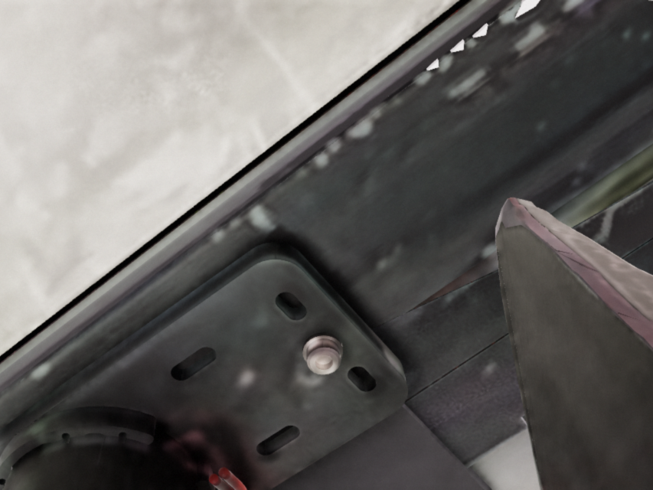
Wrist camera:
1. please estimate depth for the spot at 428,423
Tell me briefly.
Measured from the camera, the spot at 428,423 is 290 mm away.
2. How far back from the lens is the spot at 434,220? Tell me briefly.
Looking through the camera, the spot at 434,220 is about 257 mm away.
3. How far from the camera would you say the spot at 297,286 is? Tell me briefly.
From the lens, the spot at 297,286 is about 248 mm away.
